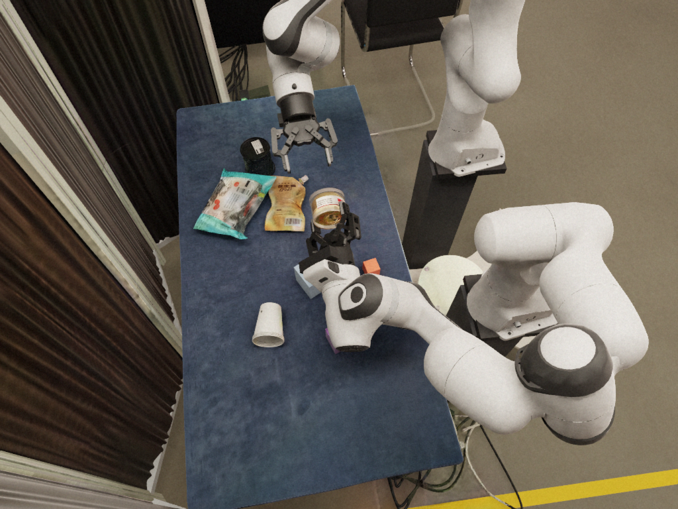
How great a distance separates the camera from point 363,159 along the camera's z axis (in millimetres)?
1491

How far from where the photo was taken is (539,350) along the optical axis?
2.215ft

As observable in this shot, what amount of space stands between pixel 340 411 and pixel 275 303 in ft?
0.968

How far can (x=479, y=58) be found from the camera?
1115mm

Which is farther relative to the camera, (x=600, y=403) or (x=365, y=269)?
(x=365, y=269)

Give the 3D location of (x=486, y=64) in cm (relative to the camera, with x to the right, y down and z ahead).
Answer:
(32.9, -42.4, 111.2)

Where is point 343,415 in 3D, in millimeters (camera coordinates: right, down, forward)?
(11, 363, 1121)

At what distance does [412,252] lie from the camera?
6.156ft

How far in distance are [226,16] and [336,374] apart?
2.238 m

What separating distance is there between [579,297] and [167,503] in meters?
1.400

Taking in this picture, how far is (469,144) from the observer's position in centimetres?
137.8

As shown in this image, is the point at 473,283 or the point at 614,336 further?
the point at 473,283

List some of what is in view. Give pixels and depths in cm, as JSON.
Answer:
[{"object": "white paper cup", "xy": [267, 313], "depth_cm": 118.5}, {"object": "black mesh pen holder", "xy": [248, 151], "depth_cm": 139.0}, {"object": "orange pouch", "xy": [288, 194], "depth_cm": 140.7}]

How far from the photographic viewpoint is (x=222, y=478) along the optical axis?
1058 mm

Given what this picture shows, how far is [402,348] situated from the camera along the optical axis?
120.0 centimetres

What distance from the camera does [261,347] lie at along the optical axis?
1.201 meters

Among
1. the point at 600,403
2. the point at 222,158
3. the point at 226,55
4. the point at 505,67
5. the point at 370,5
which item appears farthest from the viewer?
the point at 226,55

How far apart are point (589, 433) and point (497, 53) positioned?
31.38 inches
